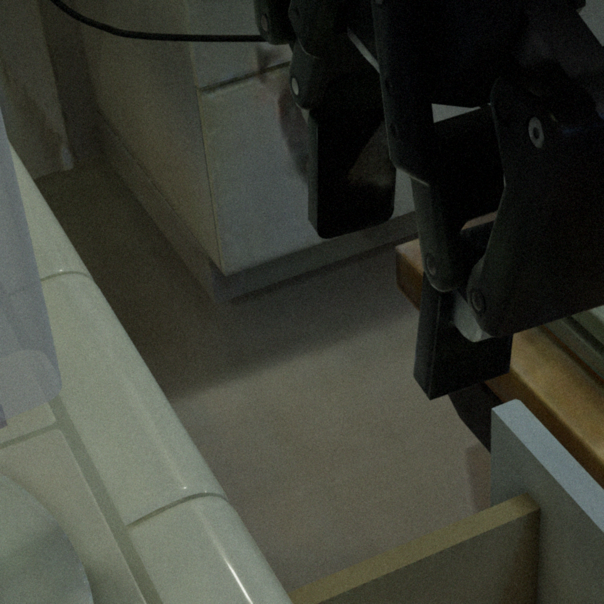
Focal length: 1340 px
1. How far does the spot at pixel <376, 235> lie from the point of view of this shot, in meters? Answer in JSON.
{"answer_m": 2.17}
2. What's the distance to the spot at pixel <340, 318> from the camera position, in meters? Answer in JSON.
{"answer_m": 2.04}
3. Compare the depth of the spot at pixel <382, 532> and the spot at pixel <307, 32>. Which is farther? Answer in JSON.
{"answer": "spot at pixel <382, 532>"}
